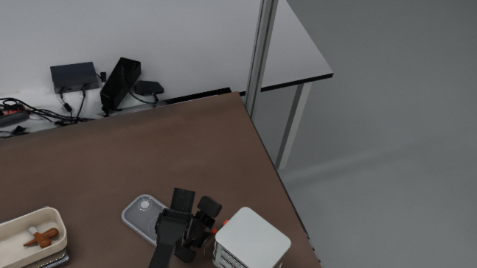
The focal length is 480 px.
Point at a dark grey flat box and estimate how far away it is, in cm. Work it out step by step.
Location: (60, 79)
Edges: (52, 80), (96, 74)
Span in the image = sqrt((96 - 52)^2 + (80 - 74)^2) = 44 px
True span: about 14.7 cm
Distance from the camera = focal length * true span / span in the image = 480 * 14.7 / 44 = 160.4 cm
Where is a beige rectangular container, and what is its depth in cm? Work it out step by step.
Location: (11, 236)
Edges: (14, 219), (31, 262)
Span in the image = sqrt((31 - 14)^2 + (262 - 219)^2) = 46 px
True span: about 12.4 cm
Distance from the camera = focal length * true span / span in the image = 480 * 12.4 / 46 = 129.4 cm
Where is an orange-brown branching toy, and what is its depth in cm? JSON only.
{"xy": [46, 241], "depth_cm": 125.8}
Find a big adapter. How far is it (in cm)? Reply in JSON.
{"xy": [115, 85], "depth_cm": 162.6}
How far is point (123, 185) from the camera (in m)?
1.46
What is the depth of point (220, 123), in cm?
166.3
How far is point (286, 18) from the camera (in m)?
2.07
